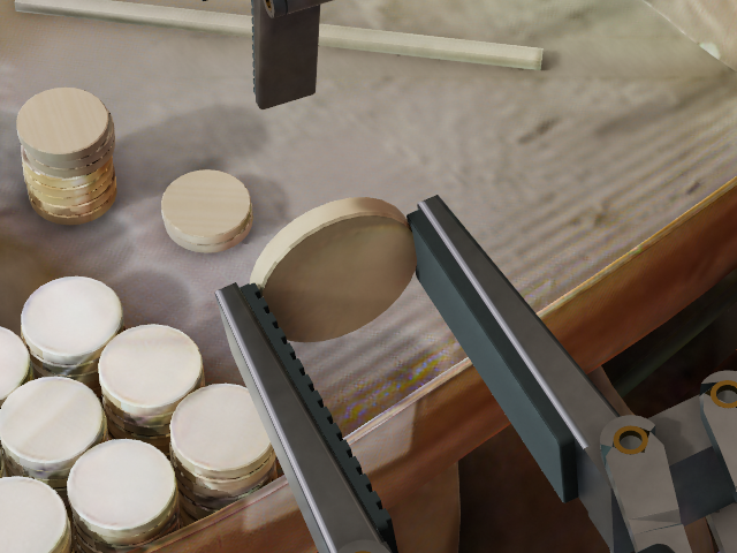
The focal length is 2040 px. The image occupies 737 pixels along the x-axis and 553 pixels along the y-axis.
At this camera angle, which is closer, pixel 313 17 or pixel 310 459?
pixel 310 459

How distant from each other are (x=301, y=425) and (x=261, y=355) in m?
0.018

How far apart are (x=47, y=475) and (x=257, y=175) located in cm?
19.3

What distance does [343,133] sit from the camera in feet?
2.736

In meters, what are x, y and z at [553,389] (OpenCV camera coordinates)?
(0.033, 0.020, 0.367)

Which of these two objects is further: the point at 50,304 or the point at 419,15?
the point at 419,15

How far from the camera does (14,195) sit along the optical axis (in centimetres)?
80.8

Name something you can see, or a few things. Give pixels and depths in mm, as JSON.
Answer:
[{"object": "thin pale wooden stick", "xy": [477, 53], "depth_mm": 857}, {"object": "wooden disc", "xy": [331, 281], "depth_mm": 400}]

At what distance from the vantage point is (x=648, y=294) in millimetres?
763

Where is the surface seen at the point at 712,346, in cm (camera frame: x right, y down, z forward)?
(26.5, 5.4, 157.8)

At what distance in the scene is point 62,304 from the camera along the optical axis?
703mm

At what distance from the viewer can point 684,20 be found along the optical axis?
2.874 feet

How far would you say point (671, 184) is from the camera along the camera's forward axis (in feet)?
2.697

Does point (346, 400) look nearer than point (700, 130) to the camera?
Yes

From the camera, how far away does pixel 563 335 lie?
740 mm

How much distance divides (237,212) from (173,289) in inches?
1.57

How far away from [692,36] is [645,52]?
0.074ft

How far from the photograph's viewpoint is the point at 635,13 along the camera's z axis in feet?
2.898
